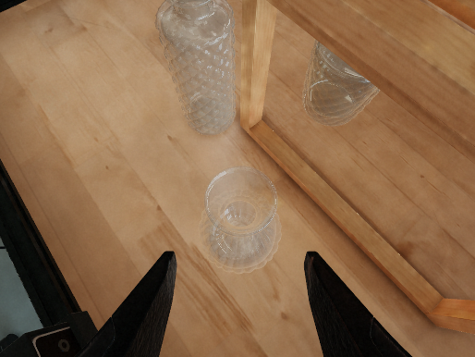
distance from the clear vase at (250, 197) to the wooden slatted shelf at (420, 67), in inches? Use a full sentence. Between the clear vase at (250, 197) and the wooden slatted shelf at (420, 67), the distance is 3.8 inches.
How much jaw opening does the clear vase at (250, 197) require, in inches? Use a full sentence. In reality, the clear vase at (250, 197) is 2.3 inches wide.
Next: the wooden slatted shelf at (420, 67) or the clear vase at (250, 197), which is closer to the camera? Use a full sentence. Between the wooden slatted shelf at (420, 67) and the clear vase at (250, 197), the one closer to the camera is the wooden slatted shelf.
